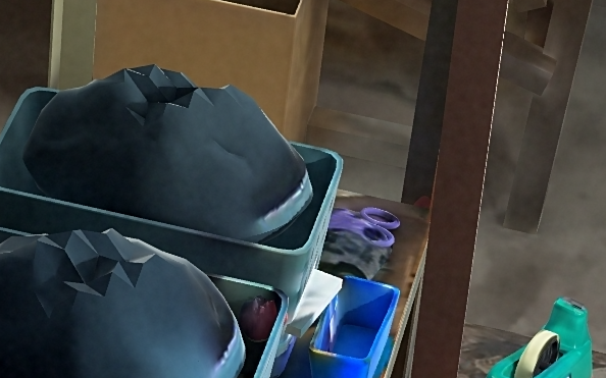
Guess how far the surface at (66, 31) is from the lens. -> The surface at (66, 31) appears at a camera distance of 4.44 m.
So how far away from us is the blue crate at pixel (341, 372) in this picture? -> Measured from the camera, the blue crate at pixel (341, 372) is 4.12 m away.
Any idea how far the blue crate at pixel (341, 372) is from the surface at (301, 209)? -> The 3D distance between the blue crate at pixel (341, 372) and the surface at (301, 209) comes to 0.18 m.
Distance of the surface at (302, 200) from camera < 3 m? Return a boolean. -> false
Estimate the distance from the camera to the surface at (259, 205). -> Measured from the camera, the surface at (259, 205) is 4.07 m away.
